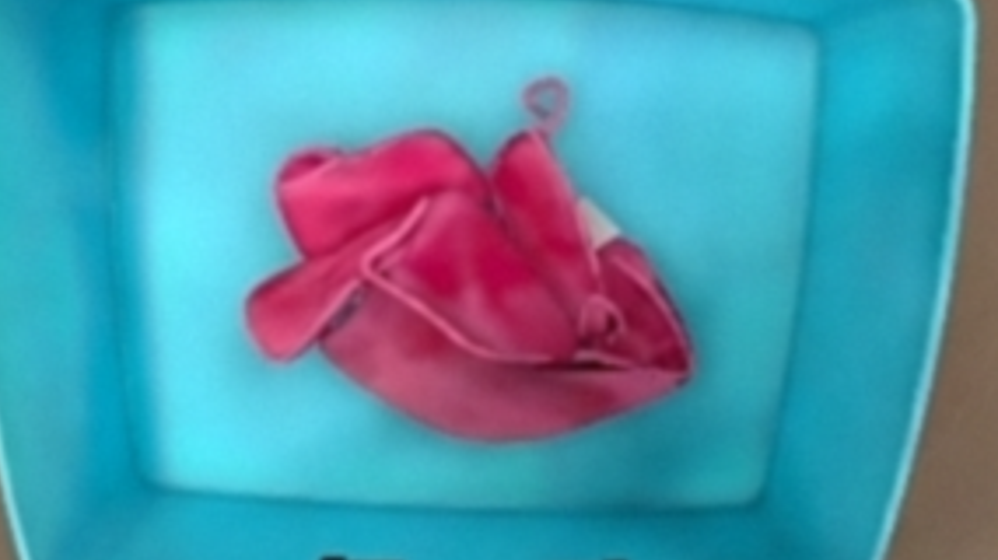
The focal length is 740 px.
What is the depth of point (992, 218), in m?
0.298
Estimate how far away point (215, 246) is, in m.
0.299
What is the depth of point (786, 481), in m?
0.306
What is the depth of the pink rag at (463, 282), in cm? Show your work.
Physical span ≈ 14.7 cm
Edge pixels: (256, 343), (615, 238)
Apparent span = √((615 − 256)² + (343 − 238)²) = 374 px
Depth = focal length × physical span ÷ apparent span = 740 × 14.7 ÷ 374 = 29.1 cm
